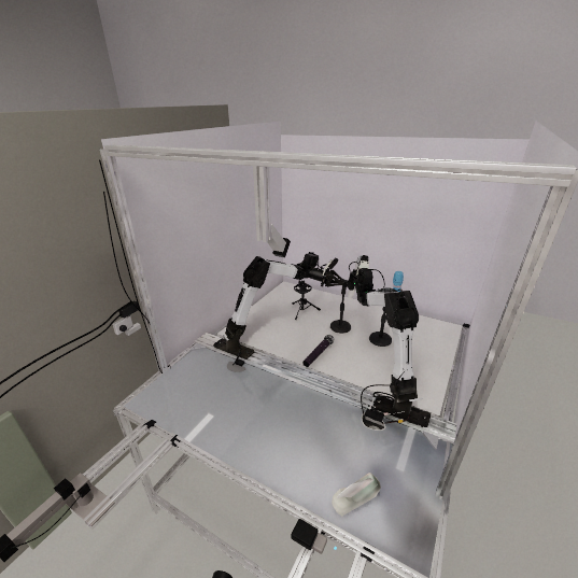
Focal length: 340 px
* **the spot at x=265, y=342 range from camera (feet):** 5.6
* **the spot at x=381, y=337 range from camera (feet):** 5.6
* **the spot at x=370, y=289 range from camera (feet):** 4.9
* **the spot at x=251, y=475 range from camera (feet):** 3.6
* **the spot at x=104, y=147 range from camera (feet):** 3.5
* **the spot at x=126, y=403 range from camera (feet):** 4.5
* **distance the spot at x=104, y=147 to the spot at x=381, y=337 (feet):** 4.6
